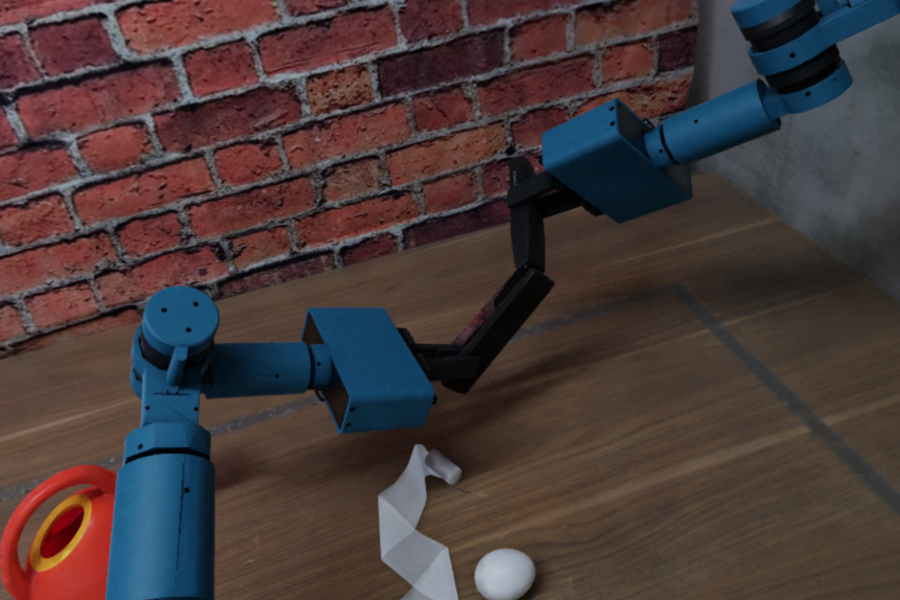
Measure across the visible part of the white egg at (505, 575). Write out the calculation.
Actual size ~ 5.4 cm
Opposite edges: (475, 575), (535, 575)
Size in pixels = 535 - 475 = 60 px
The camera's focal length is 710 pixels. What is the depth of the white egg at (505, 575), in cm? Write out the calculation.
Depth = focal length * actual size / size in pixels = 710 * 5.4 / 60 = 63.9 cm
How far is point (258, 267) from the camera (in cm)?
109.2
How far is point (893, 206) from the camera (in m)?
0.87
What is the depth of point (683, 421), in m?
0.79
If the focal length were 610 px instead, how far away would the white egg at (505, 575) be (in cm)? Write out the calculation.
Depth = focal length * actual size / size in pixels = 610 * 5.4 / 60 = 54.9 cm
